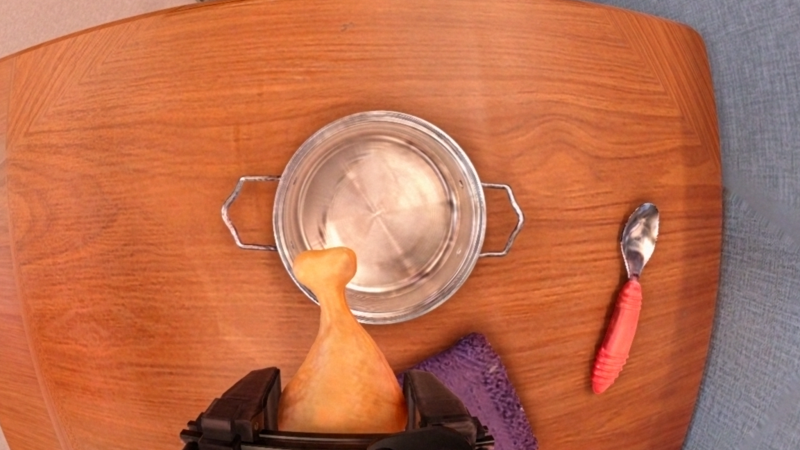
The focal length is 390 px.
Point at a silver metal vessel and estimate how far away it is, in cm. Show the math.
Position in the image: (354, 196)
Edges: (293, 154), (465, 280)
Size in pixels = √((465 − 293)² + (280 − 154)²) = 213 px
True size ≈ 10.2 cm
Depth = focal length × true size ÷ size in pixels = 390 × 10.2 ÷ 213 = 18.7 cm
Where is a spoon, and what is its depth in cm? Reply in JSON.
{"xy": [641, 223], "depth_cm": 20.8}
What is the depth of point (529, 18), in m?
0.21
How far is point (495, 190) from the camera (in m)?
0.21
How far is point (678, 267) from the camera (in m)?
0.21
